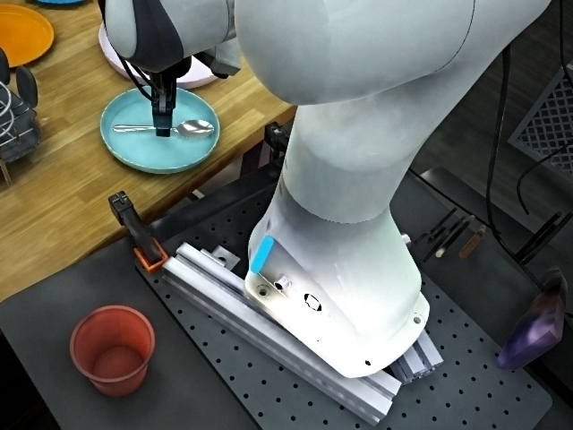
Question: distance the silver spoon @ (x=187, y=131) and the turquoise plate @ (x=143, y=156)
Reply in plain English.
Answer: The distance is about 8.9cm.

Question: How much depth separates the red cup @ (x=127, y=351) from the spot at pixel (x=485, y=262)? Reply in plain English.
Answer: The spot at pixel (x=485, y=262) sits 17.4cm further back.

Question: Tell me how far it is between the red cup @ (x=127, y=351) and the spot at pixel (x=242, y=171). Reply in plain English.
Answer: 73.9cm or so.

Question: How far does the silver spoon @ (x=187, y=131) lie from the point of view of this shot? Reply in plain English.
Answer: It's roughly 87.4cm from the lens.

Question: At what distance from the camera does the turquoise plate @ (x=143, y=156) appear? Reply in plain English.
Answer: The turquoise plate @ (x=143, y=156) sits about 82.7cm away.

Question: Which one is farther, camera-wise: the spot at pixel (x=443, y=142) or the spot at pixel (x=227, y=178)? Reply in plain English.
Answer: Probably the spot at pixel (x=443, y=142).

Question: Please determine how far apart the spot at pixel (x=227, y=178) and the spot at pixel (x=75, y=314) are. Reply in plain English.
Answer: I'd say 117.6cm.

